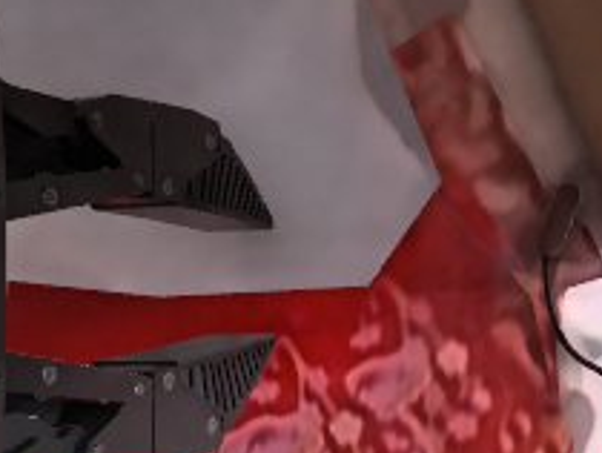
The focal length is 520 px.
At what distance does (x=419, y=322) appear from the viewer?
0.744 feet

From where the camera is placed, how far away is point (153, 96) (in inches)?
10.65

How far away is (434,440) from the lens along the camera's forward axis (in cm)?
21.6

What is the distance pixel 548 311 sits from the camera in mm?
216

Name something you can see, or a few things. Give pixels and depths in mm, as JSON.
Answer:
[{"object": "black cables", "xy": [557, 207], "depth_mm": 212}]

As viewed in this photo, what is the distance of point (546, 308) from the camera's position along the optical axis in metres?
0.216

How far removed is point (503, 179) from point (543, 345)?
79mm

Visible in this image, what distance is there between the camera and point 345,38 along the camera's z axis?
0.826ft

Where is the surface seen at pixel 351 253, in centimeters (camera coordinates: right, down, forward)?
(2.7, 1.3, 22.8)

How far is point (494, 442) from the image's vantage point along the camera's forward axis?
0.690ft

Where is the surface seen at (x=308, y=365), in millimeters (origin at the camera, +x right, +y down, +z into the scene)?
(8, 64, 236)

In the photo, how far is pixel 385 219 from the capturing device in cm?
22.8
